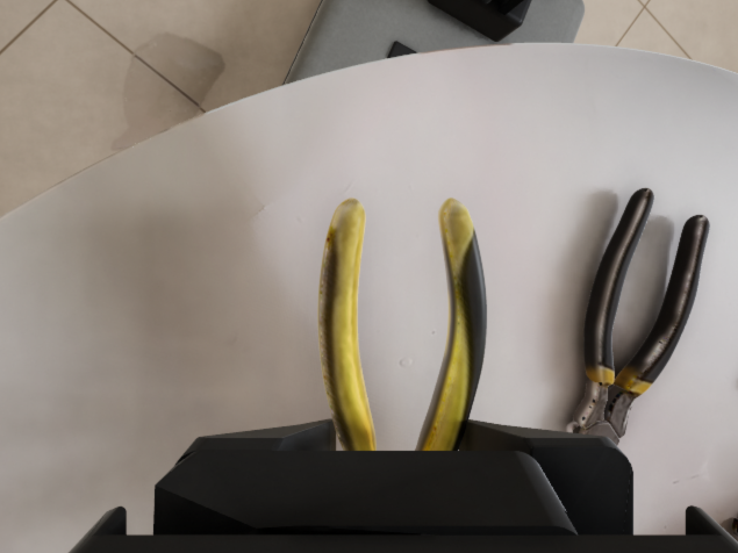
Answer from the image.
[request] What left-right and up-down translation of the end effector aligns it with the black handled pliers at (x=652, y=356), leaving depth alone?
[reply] Right: 12.2 cm / up: 1.0 cm.
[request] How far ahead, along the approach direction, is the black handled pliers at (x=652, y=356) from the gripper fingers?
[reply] About 5.8 cm.
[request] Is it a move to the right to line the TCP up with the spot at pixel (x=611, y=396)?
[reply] Yes.
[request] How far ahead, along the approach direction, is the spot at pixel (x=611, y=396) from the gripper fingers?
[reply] About 5.7 cm.
